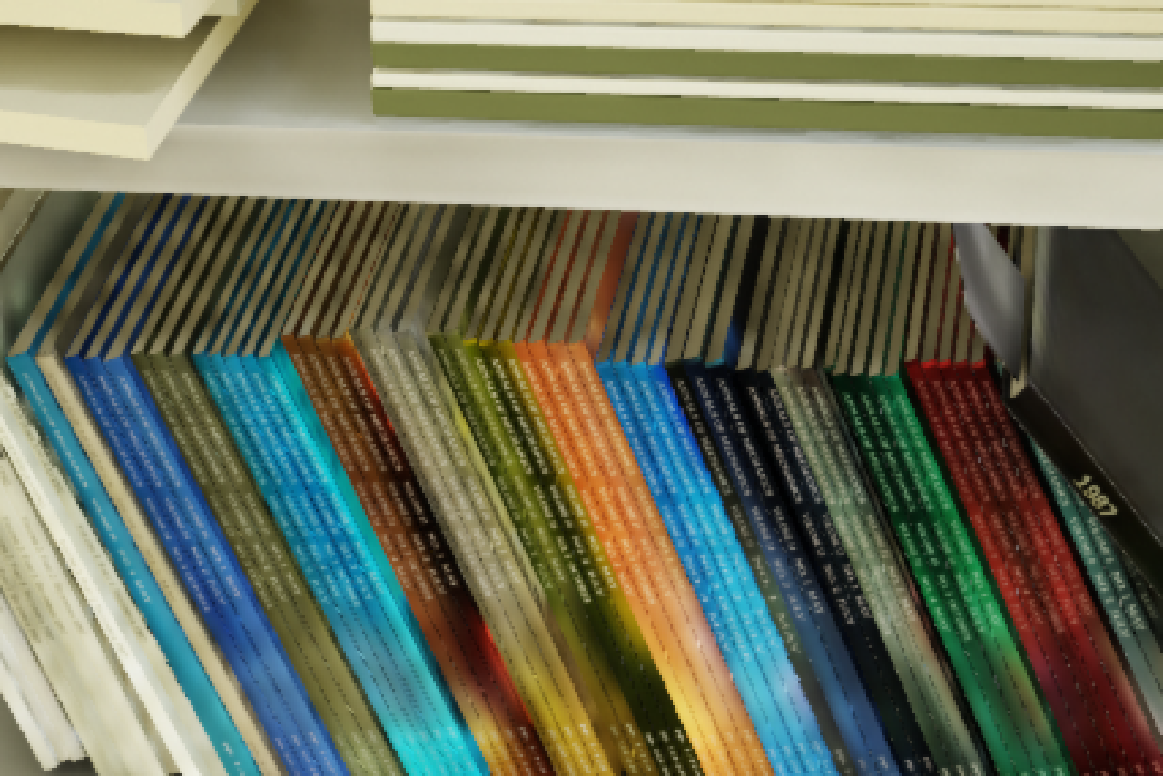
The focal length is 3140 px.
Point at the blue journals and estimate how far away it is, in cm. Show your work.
Pixel: (652, 426)
Opposite edges: (633, 231), (765, 753)
Size in the image = sqrt((765 - 633)^2 + (753 - 231)^2) = 538 px
Physical size: about 22.1 cm
Depth = focal length * physical size / size in the image = 3140 * 22.1 / 538 = 129.0 cm
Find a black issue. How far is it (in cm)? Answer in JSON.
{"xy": [916, 752], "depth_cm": 128.0}
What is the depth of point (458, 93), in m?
0.943
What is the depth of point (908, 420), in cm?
118.2
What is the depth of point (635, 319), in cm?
122.6
